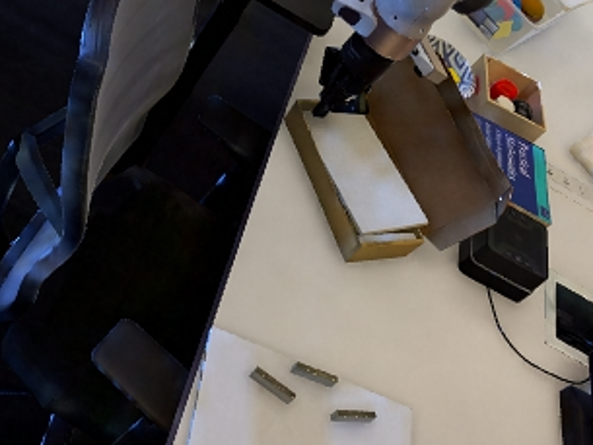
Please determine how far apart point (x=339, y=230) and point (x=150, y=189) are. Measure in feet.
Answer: Around 1.4 feet.
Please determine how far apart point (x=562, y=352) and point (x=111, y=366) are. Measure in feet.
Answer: Around 2.4 feet.
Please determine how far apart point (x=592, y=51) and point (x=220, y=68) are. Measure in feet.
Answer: Around 3.3 feet.
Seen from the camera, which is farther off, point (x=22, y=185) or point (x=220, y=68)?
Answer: Point (x=220, y=68).
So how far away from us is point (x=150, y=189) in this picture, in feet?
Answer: Around 5.6 feet.
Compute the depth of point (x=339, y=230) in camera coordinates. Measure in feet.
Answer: Around 4.7 feet.
